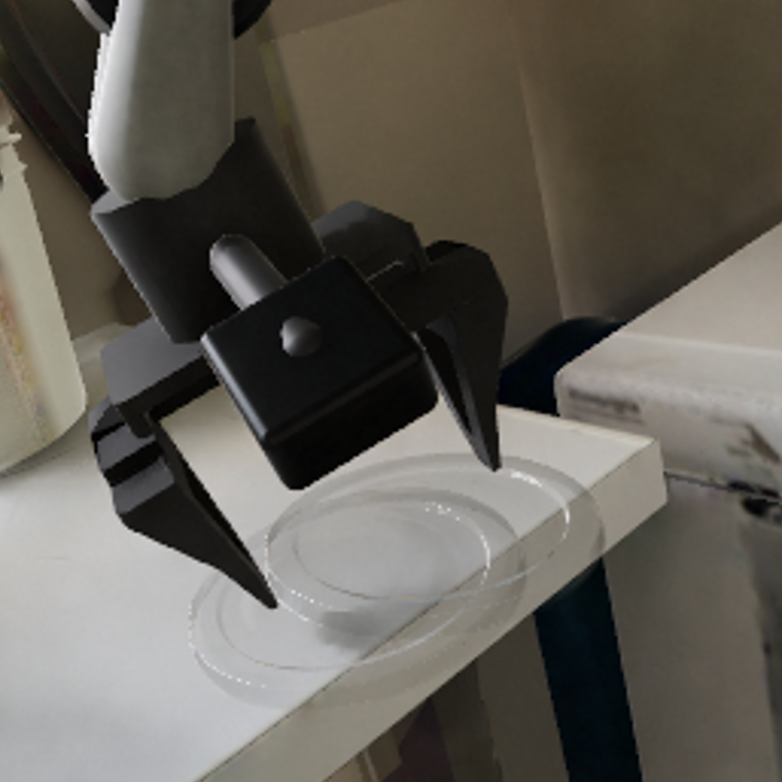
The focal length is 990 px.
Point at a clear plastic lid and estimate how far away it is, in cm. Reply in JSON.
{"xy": [354, 540], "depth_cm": 36.7}
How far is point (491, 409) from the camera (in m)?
0.33
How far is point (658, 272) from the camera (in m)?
1.15
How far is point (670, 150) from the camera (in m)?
1.07
